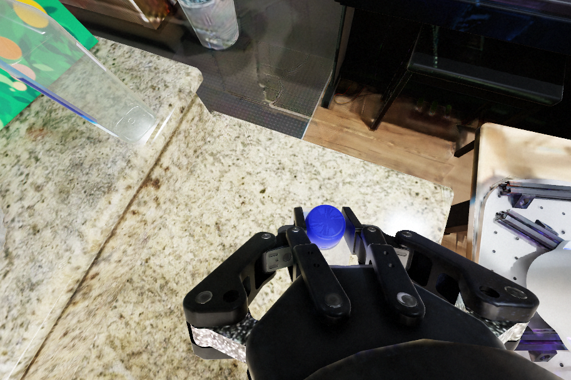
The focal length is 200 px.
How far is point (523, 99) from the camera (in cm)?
82.9
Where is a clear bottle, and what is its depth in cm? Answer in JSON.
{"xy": [9, 29], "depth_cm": 16.1}
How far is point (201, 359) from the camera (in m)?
0.318
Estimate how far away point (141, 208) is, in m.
0.329
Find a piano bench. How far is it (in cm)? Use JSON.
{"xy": [543, 81], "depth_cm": 80.8}
